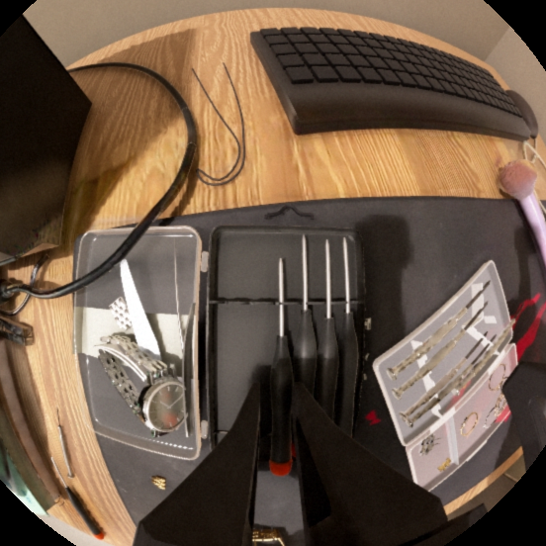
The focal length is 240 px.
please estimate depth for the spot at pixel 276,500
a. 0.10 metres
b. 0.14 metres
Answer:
a
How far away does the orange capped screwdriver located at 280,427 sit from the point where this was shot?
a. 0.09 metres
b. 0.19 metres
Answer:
a
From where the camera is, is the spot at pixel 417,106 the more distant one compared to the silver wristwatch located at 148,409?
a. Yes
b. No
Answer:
a
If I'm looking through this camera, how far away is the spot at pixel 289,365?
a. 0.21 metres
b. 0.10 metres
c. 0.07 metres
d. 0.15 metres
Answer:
b
